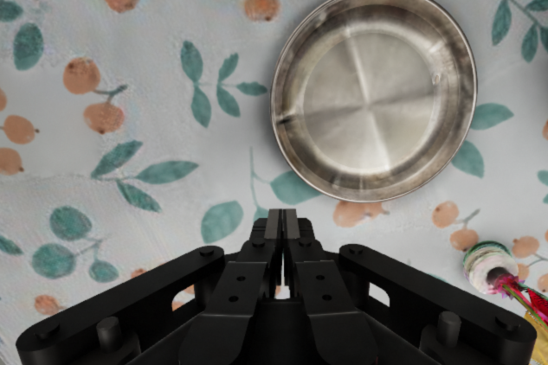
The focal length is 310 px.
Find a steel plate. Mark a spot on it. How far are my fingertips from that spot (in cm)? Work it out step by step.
Where the fingertips would meet: at (282, 232), depth ~ 15.6 cm
Steel plate: at (353, 62), depth ~ 21.1 cm
Ahead = object depth - fingertip depth = 21.1 - 15.6 = 5.5 cm
Right of the fingertips ~ 4.6 cm
Down from the fingertips ~ -10.7 cm
Distance = sqrt(ahead**2 + right**2 + down**2) = sqrt(5.5**2 + 4.6**2 + (-10.7)**2) = 12.9 cm
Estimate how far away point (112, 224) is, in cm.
24.4
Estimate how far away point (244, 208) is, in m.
0.24
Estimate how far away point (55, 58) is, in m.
0.21
